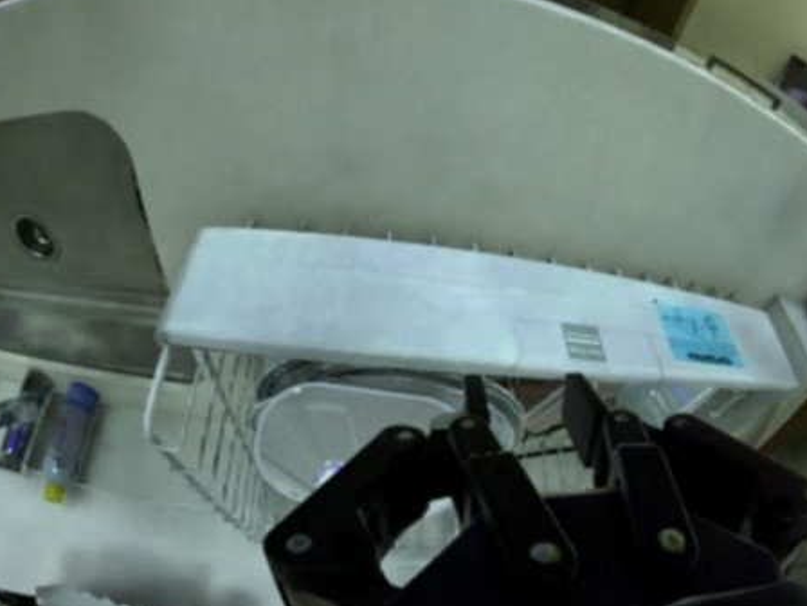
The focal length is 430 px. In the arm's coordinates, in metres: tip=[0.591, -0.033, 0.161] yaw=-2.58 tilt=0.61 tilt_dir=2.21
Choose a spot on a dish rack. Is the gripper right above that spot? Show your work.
Dish rack: at (456, 318)
Spot straight below the gripper: (477, 153)
Error right in the image ≈ -0.021 m
Error up in the image ≈ -0.063 m
Image right, in the arm's axes = (cos(yaw), sin(yaw)) = (cos(-2.58), sin(-2.58)) = (-0.846, -0.533)
Image up, in the arm's axes = (-sin(yaw), cos(yaw)) = (0.533, -0.846)
Move = error right · image right + error up · image up = -0.021 · (-0.846, -0.533) + (-0.063) · (0.533, -0.846) = (-0.016, 0.064) m
New position = tip + move = (0.591, -0.033) + (-0.016, 0.064) = (0.575, 0.031) m
Distance to move = √((-0.016)² + 0.064²) = 0.066 m
Lined up (within 0.02 m)? 0.066 ≥ 0.02, so no
